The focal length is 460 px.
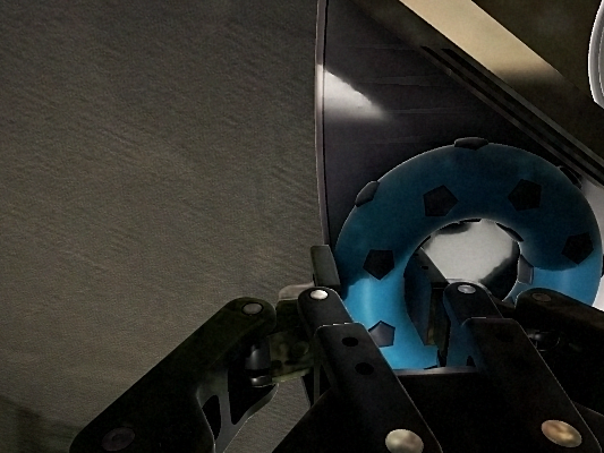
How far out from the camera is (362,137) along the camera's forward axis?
16.2 centimetres

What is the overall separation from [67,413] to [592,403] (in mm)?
1795

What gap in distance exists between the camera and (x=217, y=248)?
4.392 ft

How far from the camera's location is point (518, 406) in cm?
7.8

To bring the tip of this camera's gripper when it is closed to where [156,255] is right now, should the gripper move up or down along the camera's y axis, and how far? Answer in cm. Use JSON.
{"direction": "down", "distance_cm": 7.0}

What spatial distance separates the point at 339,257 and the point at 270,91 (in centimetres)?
108.0

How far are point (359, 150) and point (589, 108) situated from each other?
74 millimetres

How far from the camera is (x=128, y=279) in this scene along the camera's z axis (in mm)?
1367

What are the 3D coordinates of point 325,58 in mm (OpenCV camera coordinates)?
(8, -56, 151)

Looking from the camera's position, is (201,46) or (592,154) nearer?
(592,154)

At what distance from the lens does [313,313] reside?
0.378ft

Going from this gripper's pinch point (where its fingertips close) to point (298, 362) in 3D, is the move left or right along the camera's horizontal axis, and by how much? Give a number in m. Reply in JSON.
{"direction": "left", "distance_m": 0.024}

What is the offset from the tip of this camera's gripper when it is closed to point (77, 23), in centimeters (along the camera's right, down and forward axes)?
(-56.0, -50.2, 92.0)

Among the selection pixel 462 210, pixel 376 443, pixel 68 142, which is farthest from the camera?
pixel 68 142

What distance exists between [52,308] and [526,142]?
1.520m

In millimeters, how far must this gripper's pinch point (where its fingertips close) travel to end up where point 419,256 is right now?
25

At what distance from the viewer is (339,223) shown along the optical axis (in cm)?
17.5

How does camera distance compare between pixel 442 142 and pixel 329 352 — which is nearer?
pixel 329 352

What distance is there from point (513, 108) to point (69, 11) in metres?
1.228

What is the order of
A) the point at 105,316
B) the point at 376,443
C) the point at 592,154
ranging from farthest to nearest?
the point at 105,316 > the point at 592,154 > the point at 376,443

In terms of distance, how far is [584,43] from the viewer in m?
0.148

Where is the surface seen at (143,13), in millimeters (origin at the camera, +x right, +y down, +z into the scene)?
(-378, -510, 1089)

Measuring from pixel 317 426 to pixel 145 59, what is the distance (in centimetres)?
120.4

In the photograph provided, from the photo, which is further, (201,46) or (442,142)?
(201,46)

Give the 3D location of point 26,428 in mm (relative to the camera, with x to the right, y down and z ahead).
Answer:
(-951, 699, 1580)

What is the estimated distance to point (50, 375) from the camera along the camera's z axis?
4.905 ft

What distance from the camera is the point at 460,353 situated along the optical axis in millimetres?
109
